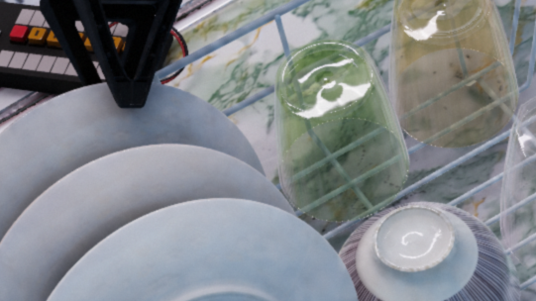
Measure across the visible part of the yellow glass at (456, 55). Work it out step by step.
Real span ≈ 7.6 cm
Endpoints: (388, 71), (508, 44)
Span in pixels = sqrt((508 - 388)^2 + (71 - 44)^2) = 123 px
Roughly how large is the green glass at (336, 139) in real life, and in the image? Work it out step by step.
Real span ≈ 11.4 cm
Endpoints: (312, 41), (357, 219)
Span in pixels = sqrt((357 - 312)^2 + (219 - 41)^2) = 184 px
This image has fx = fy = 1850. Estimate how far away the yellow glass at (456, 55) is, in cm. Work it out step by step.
Depth = focal length * real span / span in pixels = 1850 * 7.6 / 123 = 114.3 cm
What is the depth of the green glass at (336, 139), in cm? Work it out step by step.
Depth = focal length * real span / span in pixels = 1850 * 11.4 / 184 = 114.6 cm
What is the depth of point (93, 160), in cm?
99.0
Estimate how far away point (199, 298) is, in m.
0.959
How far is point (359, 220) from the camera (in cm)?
113.1
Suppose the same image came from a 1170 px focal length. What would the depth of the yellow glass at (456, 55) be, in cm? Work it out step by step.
Depth = focal length * real span / span in pixels = 1170 * 7.6 / 123 = 72.3 cm
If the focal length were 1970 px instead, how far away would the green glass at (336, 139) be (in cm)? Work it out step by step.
Depth = focal length * real span / span in pixels = 1970 * 11.4 / 184 = 122.1 cm
